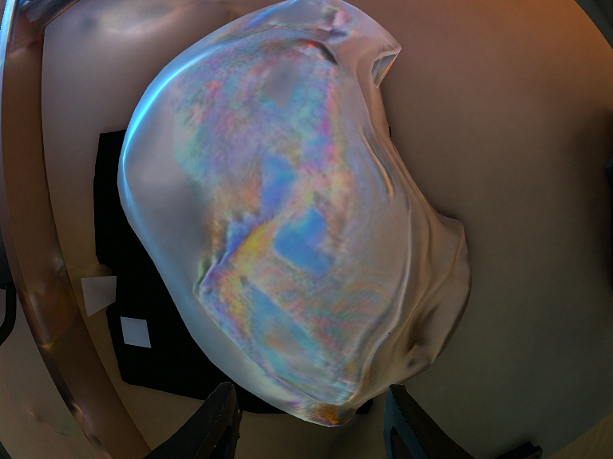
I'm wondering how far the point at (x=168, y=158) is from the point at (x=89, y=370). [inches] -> 13.2 in
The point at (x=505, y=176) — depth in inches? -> 10.6 in
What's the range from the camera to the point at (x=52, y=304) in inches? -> 10.6 in
